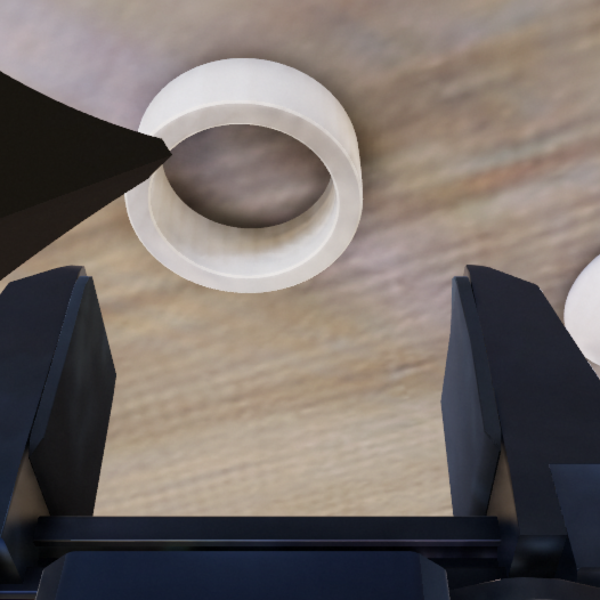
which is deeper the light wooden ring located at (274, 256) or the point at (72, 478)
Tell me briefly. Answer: It would be the light wooden ring located at (274, 256).
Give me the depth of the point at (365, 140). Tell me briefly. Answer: Around 6.2 in.
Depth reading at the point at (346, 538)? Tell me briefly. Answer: Its depth is about 3.7 in.
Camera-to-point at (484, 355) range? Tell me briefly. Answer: The camera is 4.2 in from the point at (484, 355).
